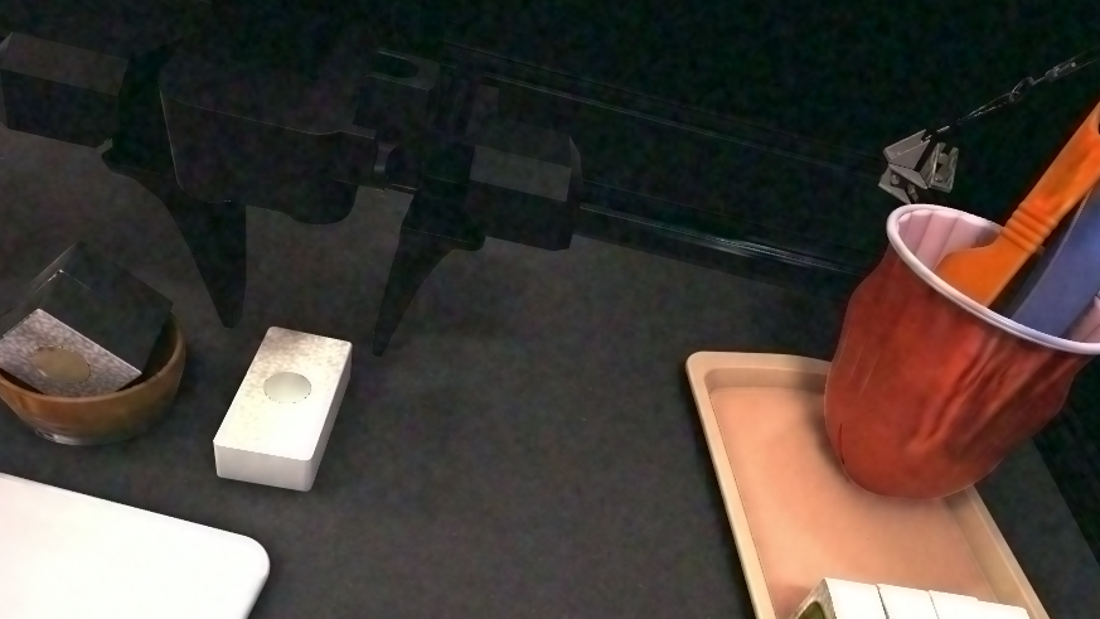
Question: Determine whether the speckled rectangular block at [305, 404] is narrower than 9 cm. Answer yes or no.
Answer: Yes

